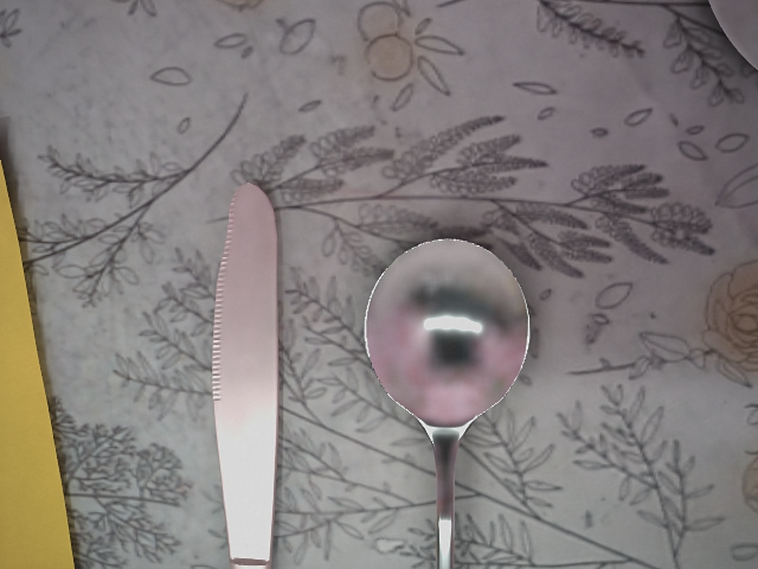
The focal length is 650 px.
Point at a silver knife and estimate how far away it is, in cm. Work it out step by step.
Location: (248, 282)
Endpoints: (212, 375), (279, 375)
Span in the image = 279 - 212 = 67 px
Real span ≈ 1.7 cm
Distance = focal length · real span / span in the image = 650 · 1.7 / 67 = 16.5 cm
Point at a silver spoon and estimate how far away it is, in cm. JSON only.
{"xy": [461, 311], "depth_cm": 15.1}
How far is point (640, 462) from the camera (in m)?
0.156
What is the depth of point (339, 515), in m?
0.163
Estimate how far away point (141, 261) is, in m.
0.157
